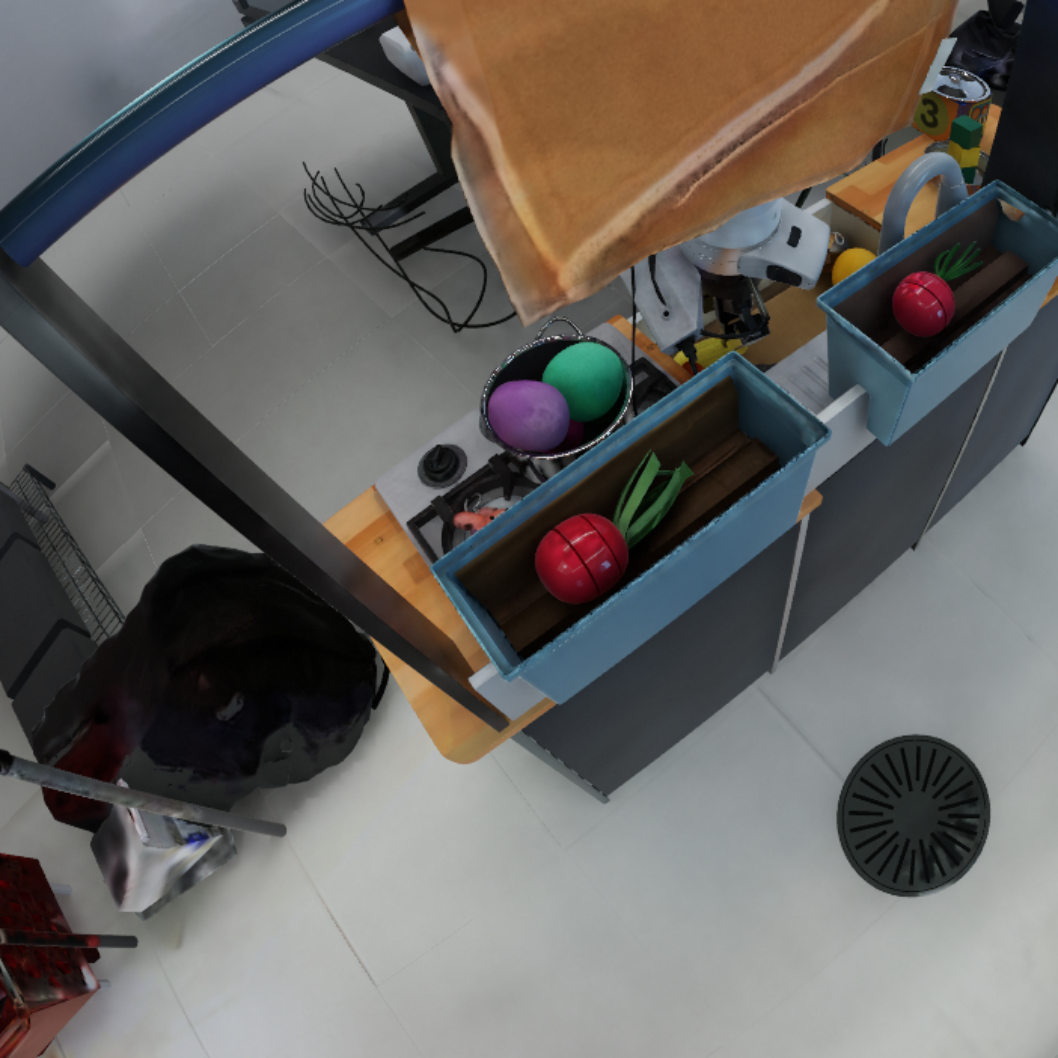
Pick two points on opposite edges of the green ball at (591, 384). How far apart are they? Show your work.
Physical size ~ 6.2 cm
Opposite edges: (565, 349), (610, 409)
Size in the image = sqrt((610 - 565)**2 + (409 - 349)**2) = 75 px
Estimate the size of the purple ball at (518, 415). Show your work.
Physical size ~ 6.5 cm
Opposite edges: (488, 415), (569, 415)
Size in the image = 569 - 488 = 81 px
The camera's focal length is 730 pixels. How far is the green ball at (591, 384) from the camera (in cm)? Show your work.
Distance from the camera = focal length * physical size / size in the image = 730 * 6.2 / 75 = 60.3 cm
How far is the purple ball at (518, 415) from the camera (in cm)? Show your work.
Distance from the camera = focal length * physical size / size in the image = 730 * 6.5 / 81 = 58.6 cm
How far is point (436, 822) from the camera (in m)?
1.159
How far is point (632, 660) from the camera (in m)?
0.664
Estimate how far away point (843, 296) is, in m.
0.489
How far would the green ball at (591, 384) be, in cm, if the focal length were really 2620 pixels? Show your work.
Distance from the camera = focal length * physical size / size in the image = 2620 * 6.2 / 75 = 216.6 cm
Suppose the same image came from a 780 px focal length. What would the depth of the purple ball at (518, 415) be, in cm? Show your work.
Distance from the camera = focal length * physical size / size in the image = 780 * 6.5 / 81 = 62.6 cm
